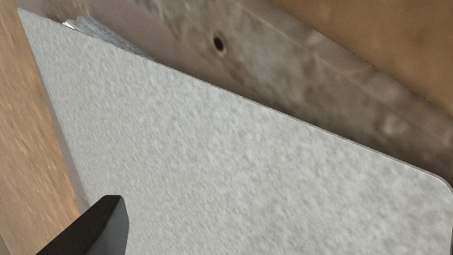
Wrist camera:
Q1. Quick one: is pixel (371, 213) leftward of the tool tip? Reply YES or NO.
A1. NO.

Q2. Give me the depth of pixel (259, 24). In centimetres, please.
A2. Roughly 16.7 centimeters.

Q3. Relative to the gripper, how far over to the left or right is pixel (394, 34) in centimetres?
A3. Right by 2.6 centimeters.

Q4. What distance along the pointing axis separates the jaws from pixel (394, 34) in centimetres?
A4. Roughly 4.5 centimeters.

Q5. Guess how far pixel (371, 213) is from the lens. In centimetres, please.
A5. Roughly 13.6 centimeters.

